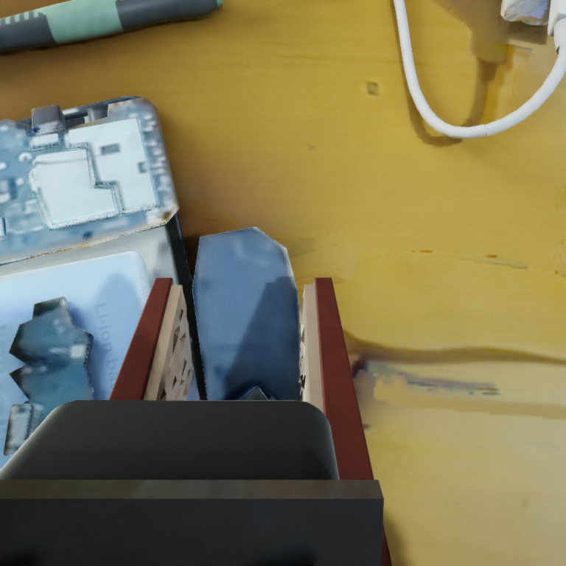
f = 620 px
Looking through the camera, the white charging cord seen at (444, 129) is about 190 millimetres away.
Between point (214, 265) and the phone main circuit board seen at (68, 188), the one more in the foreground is point (214, 265).
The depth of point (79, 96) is 215 millimetres.
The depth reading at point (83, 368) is 160 millimetres.
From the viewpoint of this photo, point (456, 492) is 157 millimetres away.
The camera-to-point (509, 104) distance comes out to 206 millimetres.
